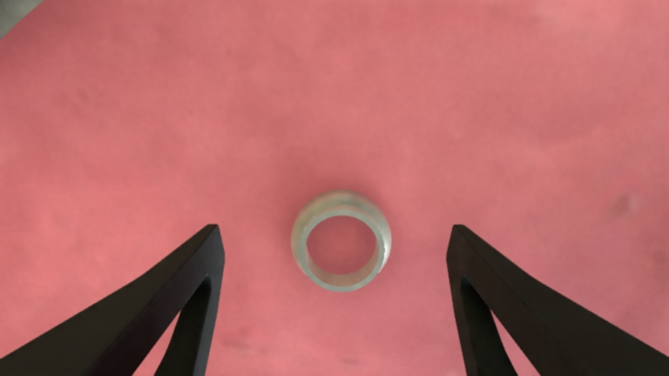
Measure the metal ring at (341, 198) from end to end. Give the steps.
Real size ~ 3.6 cm
Edge pixels: (305, 275), (376, 204)
Apparent size = sqrt((376 - 305)**2 + (275 - 204)**2) = 100 px
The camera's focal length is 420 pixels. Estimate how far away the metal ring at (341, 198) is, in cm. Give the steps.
Depth = focal length * real size / apparent size = 420 * 3.6 / 100 = 15.1 cm
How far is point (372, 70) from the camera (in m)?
0.15
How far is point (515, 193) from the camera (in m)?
0.16
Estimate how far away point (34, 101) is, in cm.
15.7
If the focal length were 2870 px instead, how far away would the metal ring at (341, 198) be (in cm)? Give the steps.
Depth = focal length * real size / apparent size = 2870 * 3.6 / 100 = 103.3 cm
